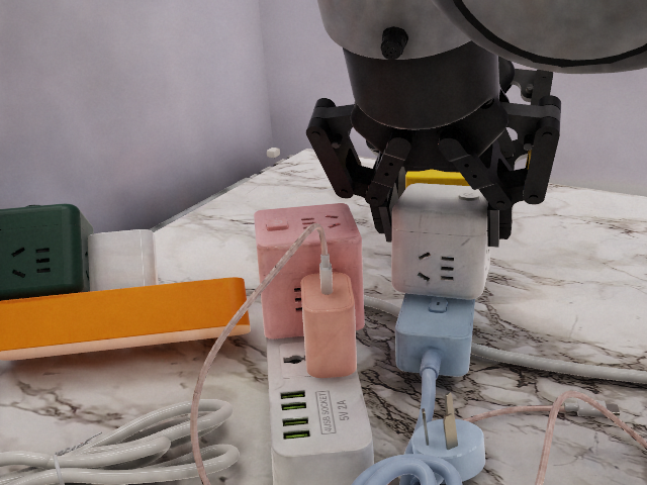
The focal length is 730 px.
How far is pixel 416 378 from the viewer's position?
441 millimetres

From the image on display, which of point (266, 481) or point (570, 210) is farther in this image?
point (570, 210)

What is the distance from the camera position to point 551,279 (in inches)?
21.47

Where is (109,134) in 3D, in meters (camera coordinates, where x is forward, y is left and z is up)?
(0.688, 0.201, 0.101)

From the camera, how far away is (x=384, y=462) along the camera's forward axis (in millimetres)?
338

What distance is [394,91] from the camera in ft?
1.116

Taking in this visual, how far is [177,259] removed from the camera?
1.981 feet

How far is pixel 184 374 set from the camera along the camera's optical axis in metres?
0.455

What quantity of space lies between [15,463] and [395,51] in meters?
0.262

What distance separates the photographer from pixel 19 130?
60.4 cm

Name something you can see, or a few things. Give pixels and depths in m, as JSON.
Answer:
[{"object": "white socket cube", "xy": [441, 229], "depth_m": 0.436}, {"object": "orange block", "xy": [55, 328], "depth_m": 0.435}, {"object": "light blue power strip", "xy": [437, 333], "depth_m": 0.413}, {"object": "small pink plug", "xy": [335, 332], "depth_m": 0.379}]

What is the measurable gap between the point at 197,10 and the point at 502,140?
40.3 centimetres

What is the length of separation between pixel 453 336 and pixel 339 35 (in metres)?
0.180

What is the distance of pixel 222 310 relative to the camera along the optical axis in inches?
17.56

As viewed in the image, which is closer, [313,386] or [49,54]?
[313,386]

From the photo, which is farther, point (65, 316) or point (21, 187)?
point (21, 187)

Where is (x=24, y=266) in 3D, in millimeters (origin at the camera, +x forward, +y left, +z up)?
(444, 181, -14)

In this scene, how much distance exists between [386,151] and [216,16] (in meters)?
0.469
